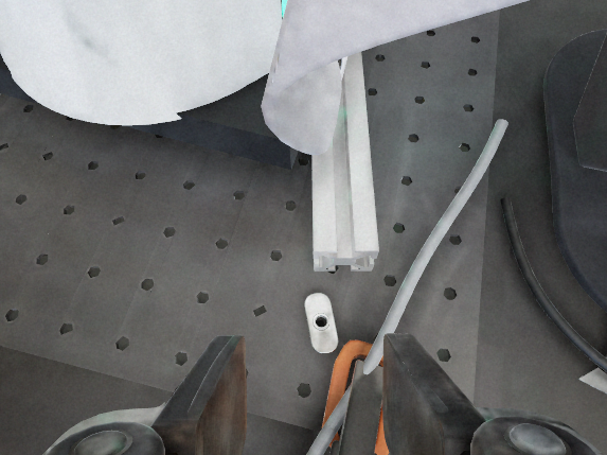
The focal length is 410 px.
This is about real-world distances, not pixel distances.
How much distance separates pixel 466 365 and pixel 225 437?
0.123 m

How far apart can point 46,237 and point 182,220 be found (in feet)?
0.205

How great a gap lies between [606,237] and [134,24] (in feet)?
0.699

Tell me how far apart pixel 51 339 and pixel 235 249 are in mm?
83

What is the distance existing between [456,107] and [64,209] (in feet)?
0.661

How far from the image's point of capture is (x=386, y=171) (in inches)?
7.74

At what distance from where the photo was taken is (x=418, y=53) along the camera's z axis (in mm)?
227

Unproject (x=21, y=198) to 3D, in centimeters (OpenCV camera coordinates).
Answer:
(-13.7, -1.4, 20.0)

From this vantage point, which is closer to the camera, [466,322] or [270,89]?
[270,89]

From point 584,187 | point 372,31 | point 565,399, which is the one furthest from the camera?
point 584,187

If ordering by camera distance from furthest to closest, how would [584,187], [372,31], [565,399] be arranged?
[584,187] → [565,399] → [372,31]

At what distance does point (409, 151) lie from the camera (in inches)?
7.91

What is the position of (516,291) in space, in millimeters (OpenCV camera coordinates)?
(96, 29, 184)

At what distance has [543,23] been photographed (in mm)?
250

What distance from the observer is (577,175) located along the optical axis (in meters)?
0.197

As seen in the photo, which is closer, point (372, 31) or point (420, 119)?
point (372, 31)

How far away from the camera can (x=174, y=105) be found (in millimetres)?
160

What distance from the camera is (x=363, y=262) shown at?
17.2 centimetres

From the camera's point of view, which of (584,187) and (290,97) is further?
(584,187)

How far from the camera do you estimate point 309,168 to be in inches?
7.83

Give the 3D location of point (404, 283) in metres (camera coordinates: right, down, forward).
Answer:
(0.039, 0.021, 0.157)

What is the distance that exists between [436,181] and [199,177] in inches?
4.51

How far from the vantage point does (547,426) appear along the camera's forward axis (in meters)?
0.043
